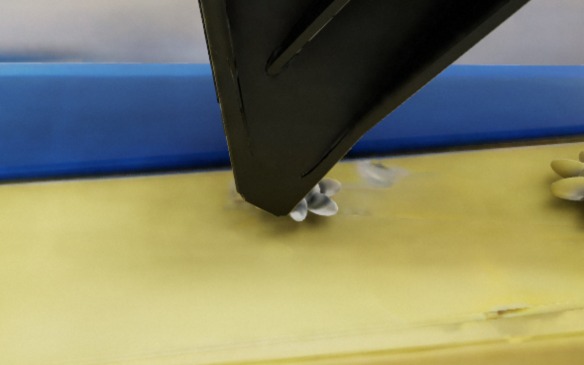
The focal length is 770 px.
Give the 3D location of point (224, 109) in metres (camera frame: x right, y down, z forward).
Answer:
(-0.013, -0.014, 0.152)

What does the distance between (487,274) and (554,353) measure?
0.019 metres

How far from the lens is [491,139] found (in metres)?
0.218

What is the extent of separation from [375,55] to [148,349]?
0.070m

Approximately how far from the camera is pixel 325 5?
13.8cm

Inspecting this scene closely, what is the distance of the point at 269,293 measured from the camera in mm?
160

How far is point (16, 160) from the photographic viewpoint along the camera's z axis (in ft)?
0.635

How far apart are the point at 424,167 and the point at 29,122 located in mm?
109

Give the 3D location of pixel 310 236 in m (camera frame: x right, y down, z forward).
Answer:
(0.004, 0.012, 0.177)

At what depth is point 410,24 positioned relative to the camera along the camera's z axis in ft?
0.488

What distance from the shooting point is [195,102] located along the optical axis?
0.745ft

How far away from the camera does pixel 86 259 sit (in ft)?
0.541

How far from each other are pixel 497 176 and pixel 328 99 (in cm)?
6.7

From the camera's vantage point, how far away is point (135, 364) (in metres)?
0.144

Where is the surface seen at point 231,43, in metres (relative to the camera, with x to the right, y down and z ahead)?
(-0.011, -0.026, 0.144)

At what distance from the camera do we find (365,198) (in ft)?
0.630

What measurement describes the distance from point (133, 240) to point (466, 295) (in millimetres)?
70

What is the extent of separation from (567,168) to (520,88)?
0.050m
